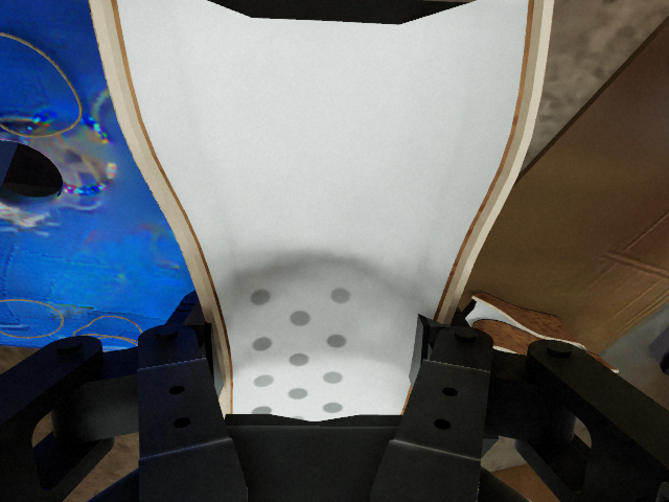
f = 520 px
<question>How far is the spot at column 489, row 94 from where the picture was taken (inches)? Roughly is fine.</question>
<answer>4 in</answer>
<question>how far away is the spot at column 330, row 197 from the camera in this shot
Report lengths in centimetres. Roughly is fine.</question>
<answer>12 cm</answer>
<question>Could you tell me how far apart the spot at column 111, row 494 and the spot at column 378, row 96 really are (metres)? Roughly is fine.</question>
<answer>0.08 m</answer>
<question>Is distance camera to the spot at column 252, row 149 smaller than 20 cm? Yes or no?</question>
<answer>yes</answer>
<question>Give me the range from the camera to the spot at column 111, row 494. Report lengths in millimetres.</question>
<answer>72 mm</answer>
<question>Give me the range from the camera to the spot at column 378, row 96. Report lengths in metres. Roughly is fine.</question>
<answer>0.11 m</answer>
